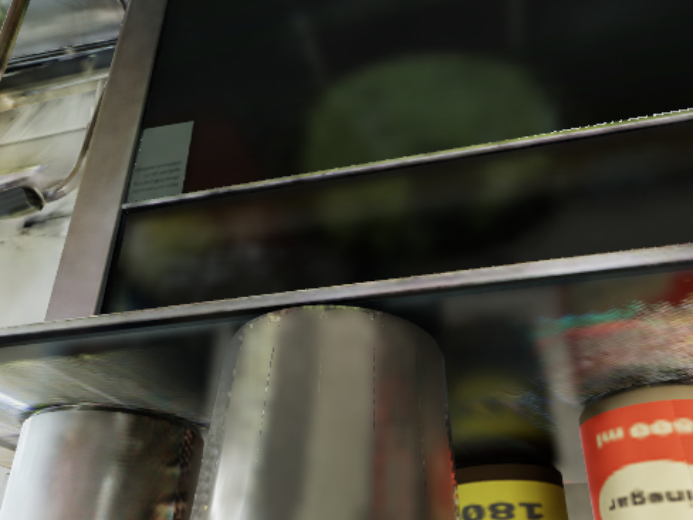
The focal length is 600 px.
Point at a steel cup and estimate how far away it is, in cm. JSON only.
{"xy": [354, 497], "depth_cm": 13.6}
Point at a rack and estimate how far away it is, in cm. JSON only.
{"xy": [39, 14], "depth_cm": 62.7}
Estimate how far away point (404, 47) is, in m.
0.42
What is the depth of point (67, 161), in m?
0.63
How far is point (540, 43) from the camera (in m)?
0.39
